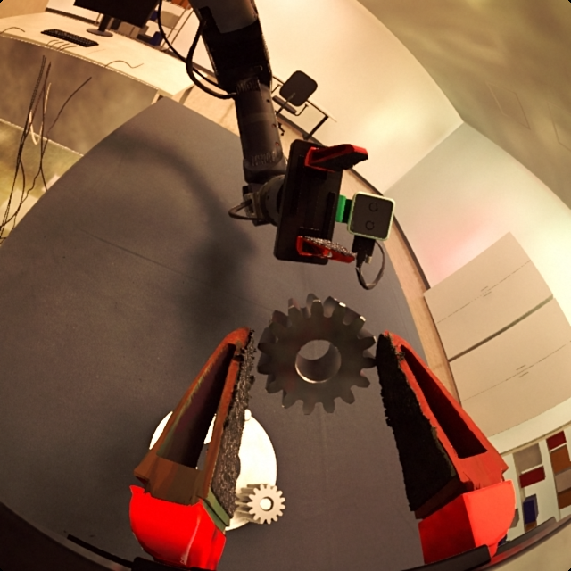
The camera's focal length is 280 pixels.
Question: How far apart, point to point, are the steel planetary gear at pixel column 344, row 362 and the keyboard at pixel column 88, row 43 in mm?
Answer: Somewhere around 1710 millimeters.

Question: How far away does the steel planetary gear at pixel column 344, row 362 sit from the point where this was shot in mm?
Answer: Estimated at 91 millimeters.

Question: Compare the point at column 259, row 384 with the point at column 127, row 302: which one is closer to the camera?
Answer: The point at column 127, row 302, by the look of it.

Question: How far away from the viewer does the keyboard at pixel column 88, row 43 sit in mm?
Answer: The keyboard at pixel column 88, row 43 sits about 737 millimeters away.

Question: Farther one, the point at column 186, row 136 or the point at column 50, row 333?
Answer: The point at column 186, row 136 is further.

